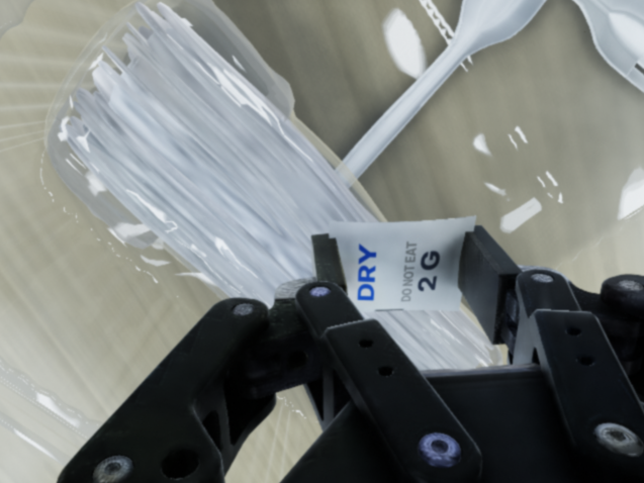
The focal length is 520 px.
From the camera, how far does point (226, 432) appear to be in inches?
4.21

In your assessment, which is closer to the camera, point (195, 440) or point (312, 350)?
point (195, 440)

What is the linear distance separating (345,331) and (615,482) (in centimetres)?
4.8

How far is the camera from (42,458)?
298 millimetres

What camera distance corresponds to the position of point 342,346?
0.10m

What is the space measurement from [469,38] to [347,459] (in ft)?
0.56

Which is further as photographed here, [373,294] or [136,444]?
[373,294]

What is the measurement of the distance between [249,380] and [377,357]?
1.62 inches

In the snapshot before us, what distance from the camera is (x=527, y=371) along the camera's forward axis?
0.323ft

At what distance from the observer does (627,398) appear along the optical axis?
81 mm

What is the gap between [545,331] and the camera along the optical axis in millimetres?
99

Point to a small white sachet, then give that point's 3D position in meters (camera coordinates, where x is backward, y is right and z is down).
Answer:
(411, 253), at (-0.163, 0.028, 0.004)

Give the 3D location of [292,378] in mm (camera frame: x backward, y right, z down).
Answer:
(-124, -7, 32)

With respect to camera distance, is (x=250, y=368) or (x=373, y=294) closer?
(x=250, y=368)

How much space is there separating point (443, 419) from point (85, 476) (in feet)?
0.17

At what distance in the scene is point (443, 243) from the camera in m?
0.16

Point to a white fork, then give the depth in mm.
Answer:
(496,18), 197 mm

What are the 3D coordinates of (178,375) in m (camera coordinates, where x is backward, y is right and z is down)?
(-0.098, -0.027, 0.025)

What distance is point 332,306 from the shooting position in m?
0.12
